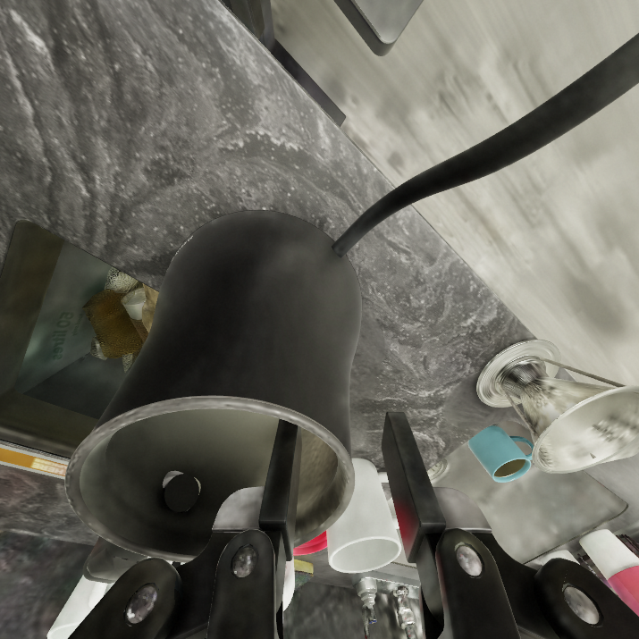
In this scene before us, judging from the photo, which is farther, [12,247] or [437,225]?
[437,225]

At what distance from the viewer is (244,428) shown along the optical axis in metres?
0.154

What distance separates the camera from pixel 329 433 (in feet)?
0.208

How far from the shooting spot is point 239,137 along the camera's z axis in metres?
0.161

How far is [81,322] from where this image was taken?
39.8 cm

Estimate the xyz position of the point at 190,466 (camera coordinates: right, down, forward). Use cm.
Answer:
(-6.0, 7.0, 11.4)

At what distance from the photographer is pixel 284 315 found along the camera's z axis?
0.296 ft

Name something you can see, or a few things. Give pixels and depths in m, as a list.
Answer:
- black kettle [264,338]: 0.076 m
- coffee dripper [592,435]: 0.229 m
- teal mug [491,449]: 0.491 m

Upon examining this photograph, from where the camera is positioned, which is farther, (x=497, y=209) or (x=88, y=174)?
(x=497, y=209)

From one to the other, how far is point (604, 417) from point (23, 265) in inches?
21.10

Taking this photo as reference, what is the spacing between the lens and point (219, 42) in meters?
0.141

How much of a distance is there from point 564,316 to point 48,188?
194.1 centimetres

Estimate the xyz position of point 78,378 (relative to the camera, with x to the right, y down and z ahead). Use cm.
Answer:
(-43.8, 10.8, 44.5)

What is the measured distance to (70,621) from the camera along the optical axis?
10.17 inches

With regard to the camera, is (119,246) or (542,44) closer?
(119,246)

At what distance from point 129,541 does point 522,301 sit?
64.61 inches

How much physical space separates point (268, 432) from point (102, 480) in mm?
91

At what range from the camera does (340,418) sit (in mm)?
75
